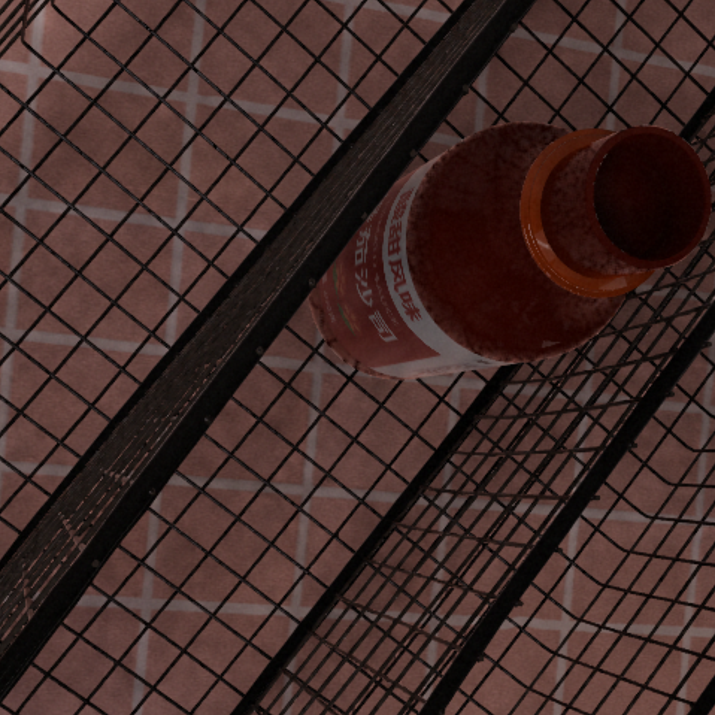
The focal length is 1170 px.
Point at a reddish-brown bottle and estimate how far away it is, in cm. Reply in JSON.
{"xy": [612, 205], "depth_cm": 21.3}
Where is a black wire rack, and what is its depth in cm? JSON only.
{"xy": [494, 23], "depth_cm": 17.6}
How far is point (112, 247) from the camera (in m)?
0.354
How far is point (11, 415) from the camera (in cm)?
34.8
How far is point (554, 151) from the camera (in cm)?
21.5
